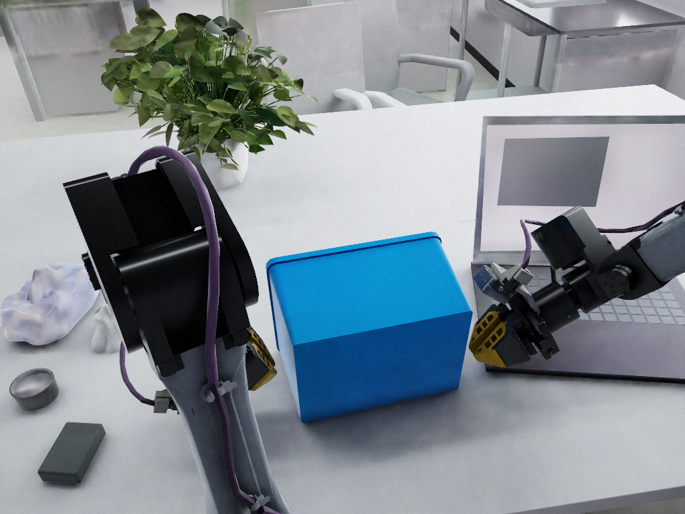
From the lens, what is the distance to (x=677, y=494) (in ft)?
2.192

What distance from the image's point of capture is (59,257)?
1.089 m

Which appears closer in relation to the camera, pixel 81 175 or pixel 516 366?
pixel 516 366

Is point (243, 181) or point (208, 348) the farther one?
point (243, 181)

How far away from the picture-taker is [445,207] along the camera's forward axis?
1185 millimetres

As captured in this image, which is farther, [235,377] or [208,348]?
[235,377]

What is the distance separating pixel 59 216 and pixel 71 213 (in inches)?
1.01

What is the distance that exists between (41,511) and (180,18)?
96.0 centimetres

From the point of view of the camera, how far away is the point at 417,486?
0.671m

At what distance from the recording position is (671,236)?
0.606 meters

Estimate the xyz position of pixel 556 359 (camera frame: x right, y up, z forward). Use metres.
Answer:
(0.306, -0.147, 0.813)

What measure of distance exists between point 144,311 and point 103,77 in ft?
3.281

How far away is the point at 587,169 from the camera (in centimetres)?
91.6

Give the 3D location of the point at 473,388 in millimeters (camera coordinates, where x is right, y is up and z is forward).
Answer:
(182, -182, 789)

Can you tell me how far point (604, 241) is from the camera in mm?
719

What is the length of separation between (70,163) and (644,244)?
51.57 inches

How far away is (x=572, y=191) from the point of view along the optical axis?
933 mm
